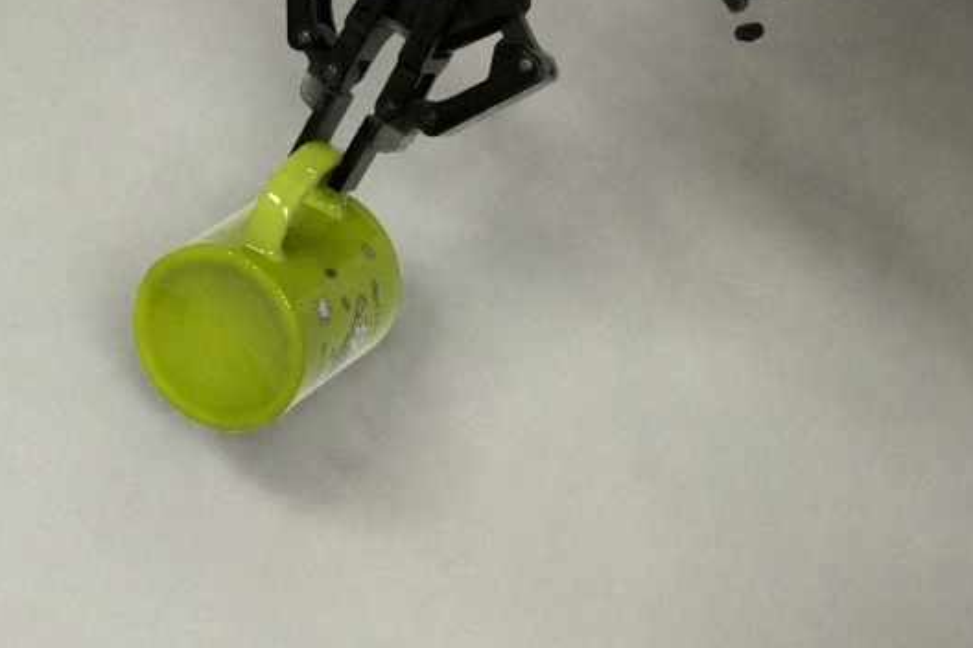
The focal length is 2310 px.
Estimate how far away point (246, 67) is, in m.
1.142
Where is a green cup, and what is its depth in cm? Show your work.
Location: (290, 258)
Edge pixels: (157, 390), (373, 217)
Size in the image = √((373 − 157)² + (390 − 217)²) = 277 px
Actual size ≈ 12.4 cm
Distance = focal length × actual size / size in the image = 2310 × 12.4 / 277 = 103.4 cm
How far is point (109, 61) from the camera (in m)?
1.142
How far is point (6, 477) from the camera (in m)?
1.051
